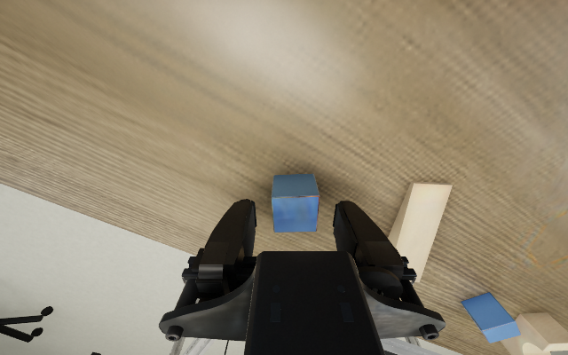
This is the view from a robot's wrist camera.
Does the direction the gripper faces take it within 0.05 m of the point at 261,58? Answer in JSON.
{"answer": false}
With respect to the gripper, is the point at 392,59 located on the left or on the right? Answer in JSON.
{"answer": "right"}
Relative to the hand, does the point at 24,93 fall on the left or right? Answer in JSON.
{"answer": "left"}
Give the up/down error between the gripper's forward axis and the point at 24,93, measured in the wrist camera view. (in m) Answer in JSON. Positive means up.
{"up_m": 0.068}
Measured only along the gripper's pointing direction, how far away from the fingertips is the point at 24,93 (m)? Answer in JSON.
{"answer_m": 0.032}
